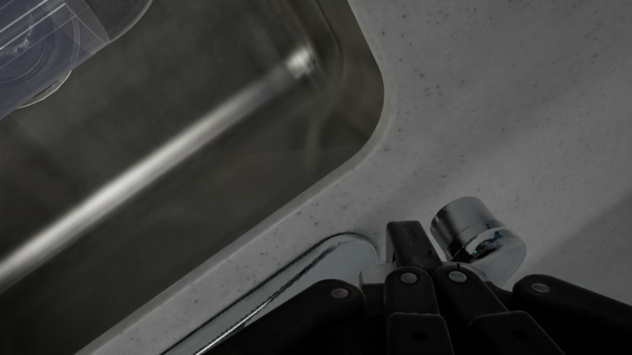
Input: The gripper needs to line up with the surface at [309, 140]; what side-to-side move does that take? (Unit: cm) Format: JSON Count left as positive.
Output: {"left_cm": 3.3}
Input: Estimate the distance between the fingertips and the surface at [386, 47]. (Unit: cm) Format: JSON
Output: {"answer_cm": 14.2}
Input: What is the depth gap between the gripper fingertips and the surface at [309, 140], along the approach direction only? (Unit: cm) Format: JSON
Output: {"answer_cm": 20.5}
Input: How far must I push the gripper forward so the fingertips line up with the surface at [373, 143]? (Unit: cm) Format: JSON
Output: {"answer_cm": 14.8}
